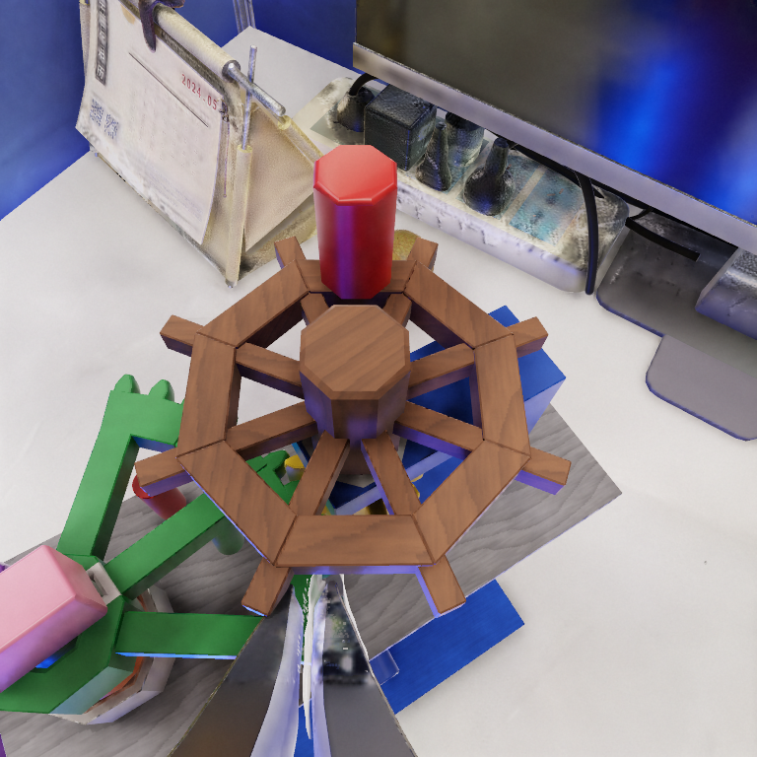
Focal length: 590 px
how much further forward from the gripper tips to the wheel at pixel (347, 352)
1.3cm

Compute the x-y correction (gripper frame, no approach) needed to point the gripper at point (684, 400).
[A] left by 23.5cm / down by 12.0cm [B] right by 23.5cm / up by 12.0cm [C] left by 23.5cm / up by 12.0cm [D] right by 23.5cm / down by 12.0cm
D

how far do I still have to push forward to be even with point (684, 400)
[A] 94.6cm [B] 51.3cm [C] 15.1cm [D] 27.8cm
D

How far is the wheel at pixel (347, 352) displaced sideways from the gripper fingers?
right by 0.8cm

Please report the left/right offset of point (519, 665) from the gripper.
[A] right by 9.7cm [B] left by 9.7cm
A

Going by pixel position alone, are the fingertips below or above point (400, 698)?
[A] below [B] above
B

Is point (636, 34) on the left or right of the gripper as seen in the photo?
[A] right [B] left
A

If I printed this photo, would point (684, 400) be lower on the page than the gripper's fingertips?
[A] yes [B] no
B

